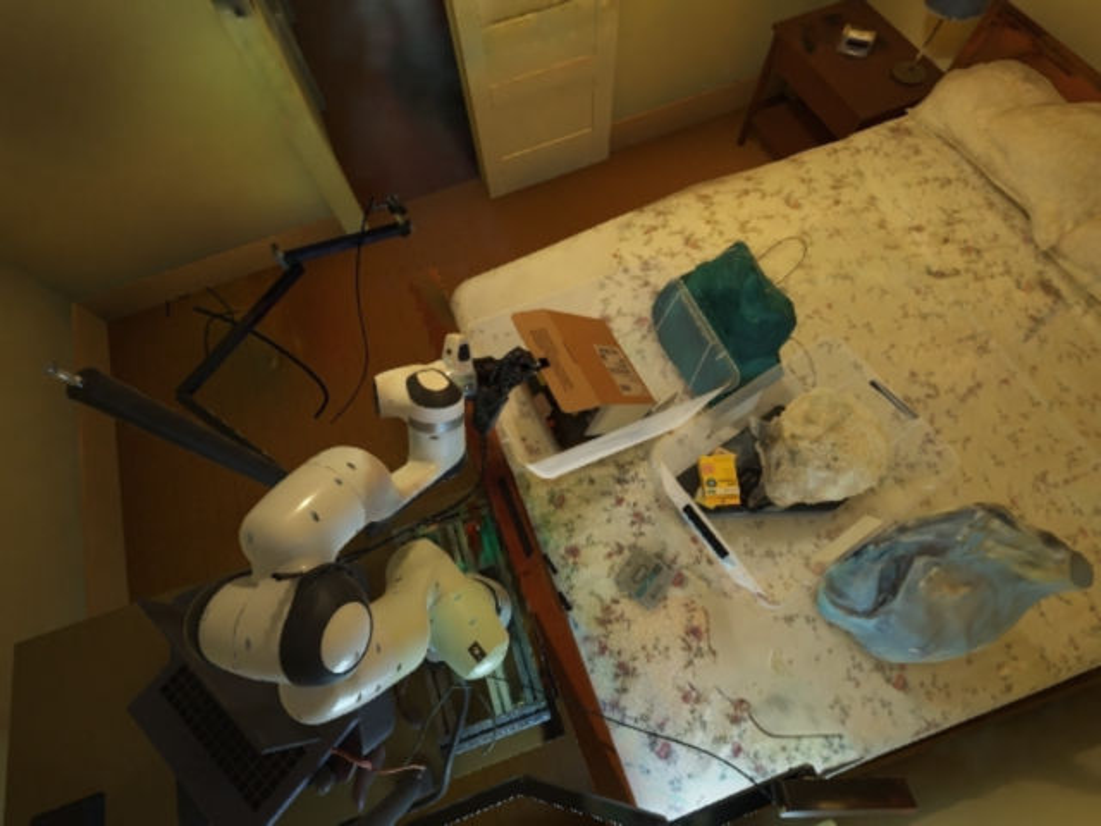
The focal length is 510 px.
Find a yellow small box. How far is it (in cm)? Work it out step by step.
Location: (726, 491)
Endpoints: (715, 456), (722, 503)
Size in the image = sqrt((722 - 715)^2 + (503 - 456)^2) = 48 px
Actual size ≈ 10.9 cm
Depth = focal length * actual size / size in the image = 510 * 10.9 / 48 = 115.8 cm
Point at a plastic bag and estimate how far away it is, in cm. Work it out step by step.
Location: (879, 597)
Endpoints: (853, 636), (1040, 528)
Size in the image = sqrt((1040 - 853)^2 + (636 - 528)^2) = 216 px
Actual size ≈ 41.0 cm
Depth = focal length * actual size / size in the image = 510 * 41.0 / 216 = 96.8 cm
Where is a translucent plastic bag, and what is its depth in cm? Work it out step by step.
Location: (857, 432)
Endpoints: (809, 390), (876, 484)
Size in the image = sqrt((876 - 809)^2 + (484 - 390)^2) = 115 px
Actual size ≈ 24.3 cm
Depth = focal length * actual size / size in the image = 510 * 24.3 / 115 = 107.8 cm
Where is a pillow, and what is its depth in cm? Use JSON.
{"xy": [955, 117], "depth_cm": 163.0}
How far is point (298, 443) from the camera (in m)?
2.206
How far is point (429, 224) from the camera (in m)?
2.635
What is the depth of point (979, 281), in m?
1.482
